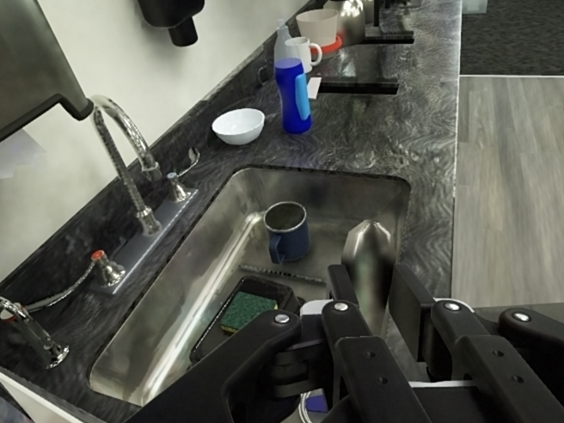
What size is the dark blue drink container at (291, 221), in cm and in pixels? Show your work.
True span ≈ 12.6 cm
Edges: (282, 202), (292, 260)
Apparent span = √((292 − 282)² + (260 − 202)²) = 59 px
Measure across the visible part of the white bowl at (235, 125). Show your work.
True span ≈ 12.9 cm
Edges: (212, 126), (263, 126)
Apparent span = 263 − 212 = 51 px
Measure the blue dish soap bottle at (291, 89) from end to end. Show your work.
True span ≈ 26.7 cm
Edges: (281, 19), (298, 134)
Apparent span = √((298 − 281)² + (134 − 19)²) = 116 px
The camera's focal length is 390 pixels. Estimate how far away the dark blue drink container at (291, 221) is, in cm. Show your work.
Distance = focal length × true span / apparent span = 390 × 12.6 / 59 = 83.3 cm
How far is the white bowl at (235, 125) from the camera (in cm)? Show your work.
Distance = focal length × true span / apparent span = 390 × 12.9 / 51 = 98.6 cm
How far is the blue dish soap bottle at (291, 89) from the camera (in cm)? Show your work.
Distance = focal length × true span / apparent span = 390 × 26.7 / 116 = 89.8 cm
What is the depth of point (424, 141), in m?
0.893
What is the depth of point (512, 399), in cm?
7.6
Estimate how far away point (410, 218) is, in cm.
70.3
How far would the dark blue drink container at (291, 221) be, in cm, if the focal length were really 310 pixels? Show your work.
Distance = focal length × true span / apparent span = 310 × 12.6 / 59 = 66.2 cm
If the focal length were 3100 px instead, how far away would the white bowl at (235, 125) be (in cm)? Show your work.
Distance = focal length × true span / apparent span = 3100 × 12.9 / 51 = 784.1 cm
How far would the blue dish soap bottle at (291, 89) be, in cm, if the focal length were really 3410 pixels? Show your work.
Distance = focal length × true span / apparent span = 3410 × 26.7 / 116 = 784.9 cm
